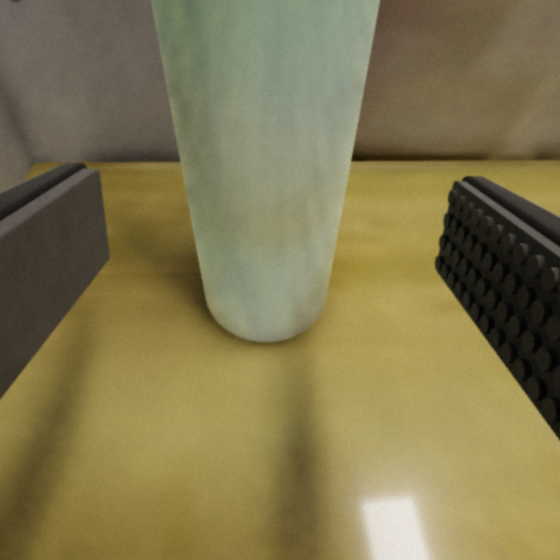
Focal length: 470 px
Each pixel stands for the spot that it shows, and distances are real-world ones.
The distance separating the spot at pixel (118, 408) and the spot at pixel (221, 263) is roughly 7 cm.
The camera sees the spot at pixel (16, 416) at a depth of 16 cm.
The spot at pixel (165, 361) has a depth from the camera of 17 cm.
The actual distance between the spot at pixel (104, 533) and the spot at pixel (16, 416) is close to 5 cm.
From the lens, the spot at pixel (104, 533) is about 14 cm away.
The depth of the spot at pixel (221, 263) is 14 cm.
